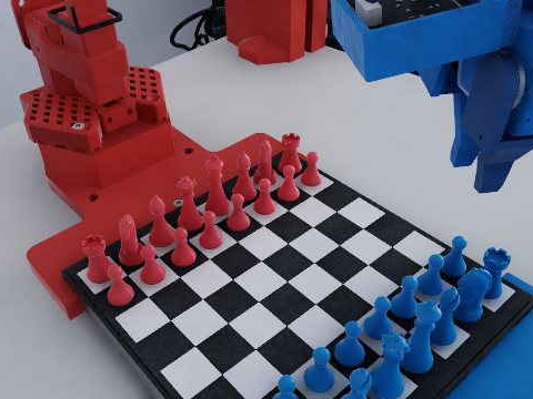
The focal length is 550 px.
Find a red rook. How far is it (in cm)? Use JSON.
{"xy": [100, 261], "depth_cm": 30.8}
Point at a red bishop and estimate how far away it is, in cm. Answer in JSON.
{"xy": [248, 186], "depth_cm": 36.2}
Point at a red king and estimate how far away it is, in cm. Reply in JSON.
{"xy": [215, 166], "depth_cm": 33.3}
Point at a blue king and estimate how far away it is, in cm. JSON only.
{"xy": [422, 362], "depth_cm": 25.9}
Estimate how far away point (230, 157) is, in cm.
41.6
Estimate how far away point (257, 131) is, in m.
0.467
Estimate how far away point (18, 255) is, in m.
0.365
